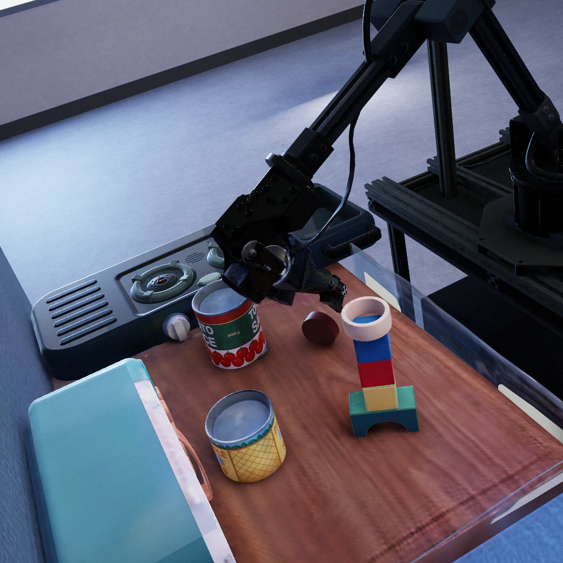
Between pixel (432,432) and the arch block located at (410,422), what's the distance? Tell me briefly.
Approximately 0.023 meters.
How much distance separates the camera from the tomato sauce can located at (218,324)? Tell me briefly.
Somewhere near 0.697 meters.
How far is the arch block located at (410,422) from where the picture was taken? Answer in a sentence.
I'd estimate 0.590 meters.
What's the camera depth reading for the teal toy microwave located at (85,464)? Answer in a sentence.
It's roughly 0.439 meters from the lens.
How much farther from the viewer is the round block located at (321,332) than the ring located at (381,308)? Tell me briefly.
Approximately 0.163 meters.
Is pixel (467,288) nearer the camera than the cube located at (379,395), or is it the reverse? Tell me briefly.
The cube located at (379,395), by the look of it.
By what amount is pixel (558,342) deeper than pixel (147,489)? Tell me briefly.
By about 0.687 meters.
